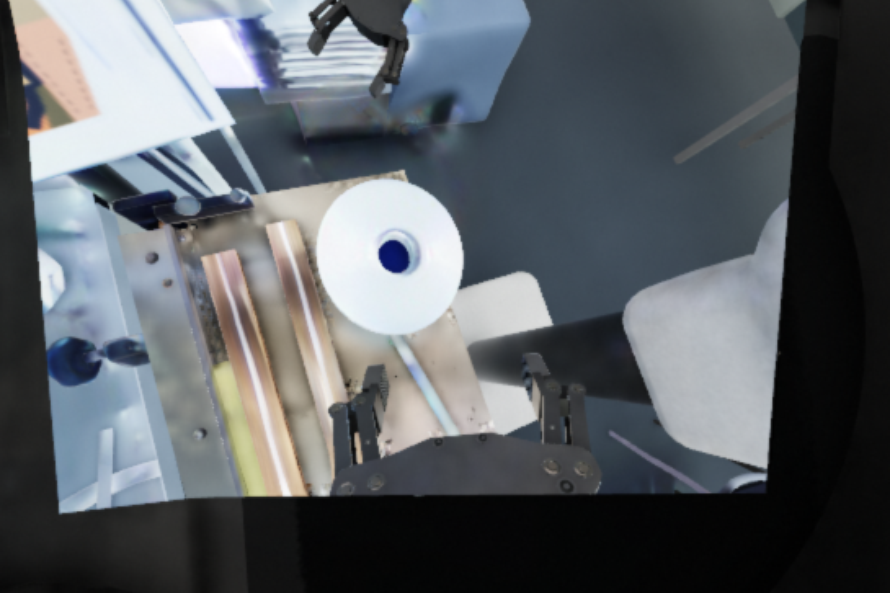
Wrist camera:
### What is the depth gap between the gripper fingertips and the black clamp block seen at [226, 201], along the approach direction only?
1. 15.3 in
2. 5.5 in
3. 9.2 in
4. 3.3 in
3

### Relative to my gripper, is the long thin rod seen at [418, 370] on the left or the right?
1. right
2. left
2

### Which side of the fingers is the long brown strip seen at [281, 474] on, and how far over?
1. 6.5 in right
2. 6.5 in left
2

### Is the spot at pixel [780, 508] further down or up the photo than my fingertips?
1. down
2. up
1

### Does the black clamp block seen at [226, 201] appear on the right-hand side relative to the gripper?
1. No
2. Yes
1

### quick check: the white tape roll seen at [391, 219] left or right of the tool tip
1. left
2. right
1

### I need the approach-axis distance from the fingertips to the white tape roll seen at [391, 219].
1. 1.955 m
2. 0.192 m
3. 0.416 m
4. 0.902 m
2

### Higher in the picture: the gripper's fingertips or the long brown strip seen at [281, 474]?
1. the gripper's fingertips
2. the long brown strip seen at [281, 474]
1

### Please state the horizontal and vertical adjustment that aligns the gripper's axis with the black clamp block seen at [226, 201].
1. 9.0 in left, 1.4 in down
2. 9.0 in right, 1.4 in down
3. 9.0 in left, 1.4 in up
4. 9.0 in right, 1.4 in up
3

